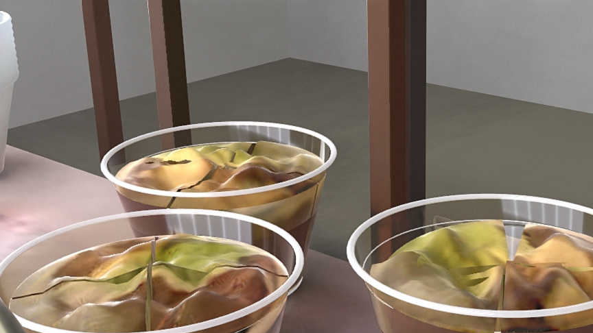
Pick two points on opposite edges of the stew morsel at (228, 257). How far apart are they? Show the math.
True size ≈ 6.7 cm
Edges: (155, 248), (284, 265)
Apparent size = sqrt((284 - 155)^2 + (265 - 248)^2) = 130 px
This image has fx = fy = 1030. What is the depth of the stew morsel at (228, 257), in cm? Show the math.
Depth = focal length * true size / apparent size = 1030 * 6.7 / 130 = 53.1 cm
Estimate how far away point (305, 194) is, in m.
0.613
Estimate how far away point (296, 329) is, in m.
0.607
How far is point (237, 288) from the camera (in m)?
0.478
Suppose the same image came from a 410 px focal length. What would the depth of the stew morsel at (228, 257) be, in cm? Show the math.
Depth = focal length * true size / apparent size = 410 * 6.7 / 130 = 21.1 cm
